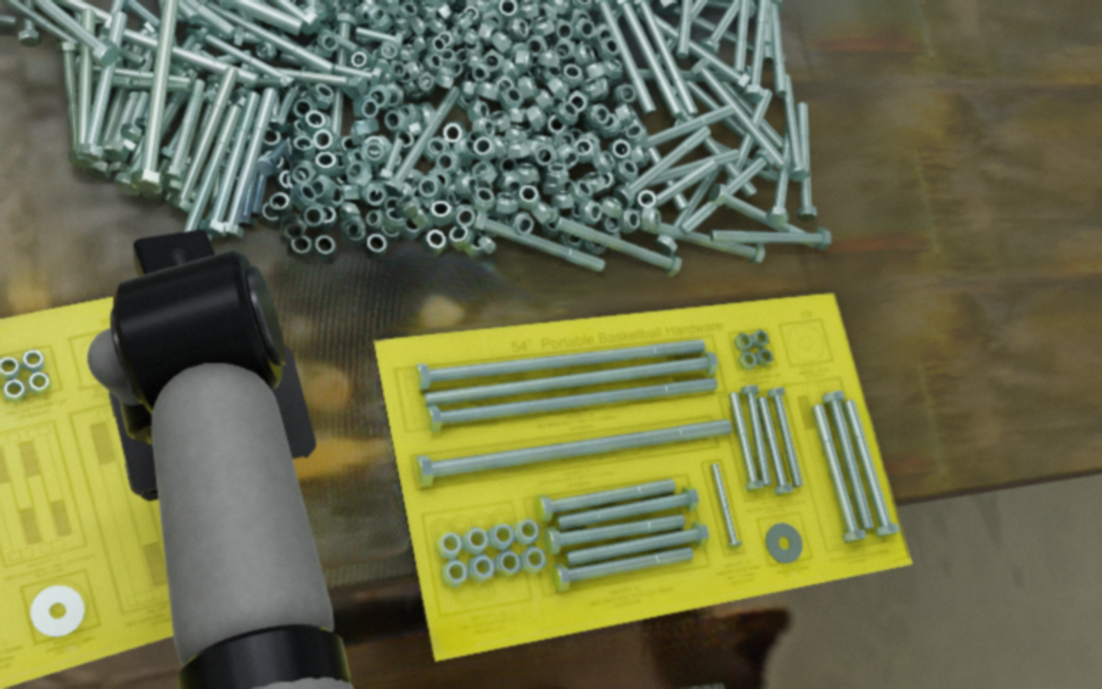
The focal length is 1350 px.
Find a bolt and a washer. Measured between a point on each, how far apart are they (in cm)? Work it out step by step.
Bolt: at (871, 483), depth ≈ 102.2 cm
Washer: at (788, 531), depth ≈ 99.2 cm
Difference in the image plane ≈ 7.6 cm
Depth difference = 102.2 - 99.2 = 3.0 cm
Straight-line distance = √(difference in the image plane² + depth difference²) = √(7.6² + 3.0²) = 8.2 cm
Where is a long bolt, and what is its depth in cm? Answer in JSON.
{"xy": [626, 442], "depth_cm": 95.9}
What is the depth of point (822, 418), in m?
1.026
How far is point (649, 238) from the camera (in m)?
1.040
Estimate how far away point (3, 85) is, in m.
0.902
